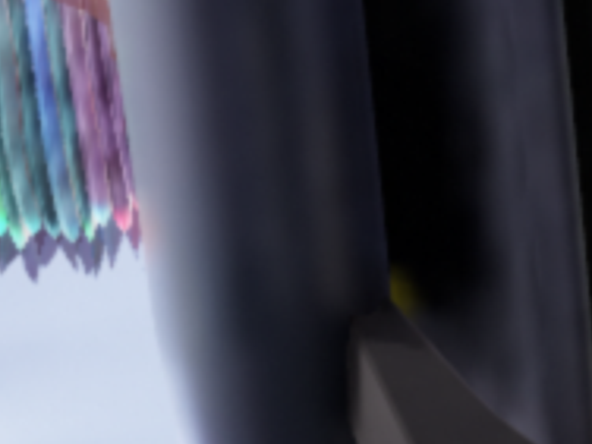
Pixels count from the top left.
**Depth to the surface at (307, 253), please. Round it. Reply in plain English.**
Somewhere near 11 cm.

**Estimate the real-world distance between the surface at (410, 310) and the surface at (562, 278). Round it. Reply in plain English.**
Close to 3 cm.

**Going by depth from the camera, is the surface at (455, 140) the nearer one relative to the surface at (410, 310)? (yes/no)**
yes

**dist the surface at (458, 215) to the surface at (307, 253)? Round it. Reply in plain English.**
Roughly 2 cm.

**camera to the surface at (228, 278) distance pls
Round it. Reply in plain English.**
Estimated at 11 cm.

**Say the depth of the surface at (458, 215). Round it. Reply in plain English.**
It's 13 cm away.

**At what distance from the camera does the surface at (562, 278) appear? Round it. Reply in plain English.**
Close to 12 cm.

